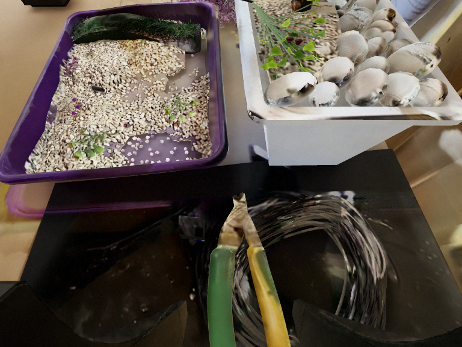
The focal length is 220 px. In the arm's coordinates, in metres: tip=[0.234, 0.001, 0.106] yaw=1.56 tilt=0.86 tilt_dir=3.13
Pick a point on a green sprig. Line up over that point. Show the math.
Green sprig: pixel (275, 51)
Where the gripper would land: (236, 295)
Gap right in the picture ~ 0.027 m
Gap up in the picture ~ 0.157 m
Picture right, in the arm's axes = (cos(yaw), sin(yaw)) = (cos(1.56), sin(1.56)) = (0.011, 1.000)
Picture up, in the arm's axes = (-sin(yaw), cos(yaw)) = (-1.000, 0.011)
Move = gap right * picture right + gap up * picture up = 0.027 * (0.011, 1.000) + 0.157 * (-1.000, 0.011) = (-0.157, 0.029) m
New position = tip + move = (0.234, 0.001) + (-0.157, 0.029) = (0.077, 0.030) m
Length of the move = sqrt((-0.157)**2 + 0.029**2) = 0.160 m
Lined up before moving (within 0.02 m)? 0.160 >= 0.02, so no
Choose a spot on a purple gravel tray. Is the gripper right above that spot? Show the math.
Purple gravel tray: pixel (205, 15)
Where the gripper would land: (236, 295)
Gap right in the picture ~ -0.048 m
Gap up in the picture ~ 0.400 m
Picture right, in the arm's axes = (cos(yaw), sin(yaw)) = (cos(1.56), sin(1.56)) = (0.011, 1.000)
Picture up, in the arm's axes = (-sin(yaw), cos(yaw)) = (-1.000, 0.011)
Move = gap right * picture right + gap up * picture up = -0.048 * (0.011, 1.000) + 0.400 * (-1.000, 0.011) = (-0.401, -0.044) m
New position = tip + move = (0.234, 0.001) + (-0.401, -0.044) = (-0.167, -0.043) m
Length of the move = sqrt((-0.401)**2 + (-0.044)**2) = 0.403 m
Lined up (within 0.02 m)? 0.403 >= 0.02, so no
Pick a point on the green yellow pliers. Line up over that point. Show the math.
Green yellow pliers: pixel (225, 255)
Where the gripper would land: (236, 295)
Gap right in the picture ~ -0.010 m
Gap up in the picture ~ 0.028 m
Picture right, in the arm's axes = (cos(yaw), sin(yaw)) = (cos(1.56), sin(1.56)) = (0.011, 1.000)
Picture up, in the arm's axes = (-sin(yaw), cos(yaw)) = (-1.000, 0.011)
Move = gap right * picture right + gap up * picture up = -0.010 * (0.011, 1.000) + 0.028 * (-1.000, 0.011) = (-0.028, -0.010) m
New position = tip + move = (0.234, 0.001) + (-0.028, -0.010) = (0.206, -0.009) m
Length of the move = sqrt((-0.028)**2 + (-0.010)**2) = 0.030 m
Lined up before moving (within 0.02 m)? 0.030 >= 0.02, so no
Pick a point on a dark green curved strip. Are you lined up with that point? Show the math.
Dark green curved strip: pixel (130, 22)
Where the gripper would land: (236, 295)
Gap right in the picture ~ -0.158 m
Gap up in the picture ~ 0.357 m
Picture right, in the arm's axes = (cos(yaw), sin(yaw)) = (cos(1.56), sin(1.56)) = (0.011, 1.000)
Picture up, in the arm's axes = (-sin(yaw), cos(yaw)) = (-1.000, 0.011)
Move = gap right * picture right + gap up * picture up = -0.158 * (0.011, 1.000) + 0.357 * (-1.000, 0.011) = (-0.359, -0.154) m
New position = tip + move = (0.234, 0.001) + (-0.359, -0.154) = (-0.125, -0.153) m
Length of the move = sqrt((-0.359)**2 + (-0.154)**2) = 0.391 m
Lined up (within 0.02 m)? 0.391 >= 0.02, so no
